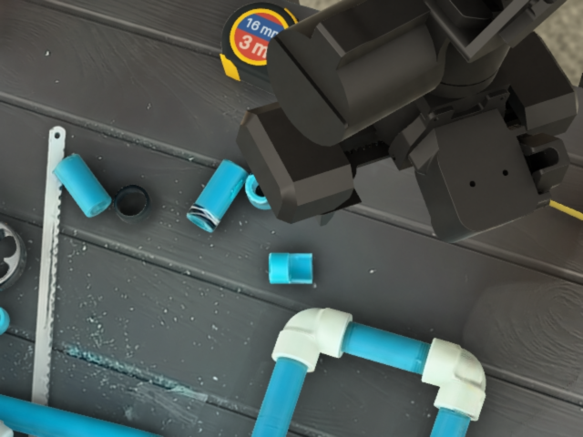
The camera is separated from the short black cylinder located at <139, 219> by 1031 mm.
In this image, the depth of pixel <23, 89> is roughly 1070 mm.
The camera's distance to the hacksaw blade located at <53, 180> comes out to 1048 mm.
The scene depth at the blue pipe stub located at <199, 213> is 1011 mm.
The distance from the camera to the short blue pipe located at <81, 188> is 1024 mm.
The segment joining the hacksaw blade located at <53, 180> and the short black cylinder located at <139, 219> has a length of 71 mm.
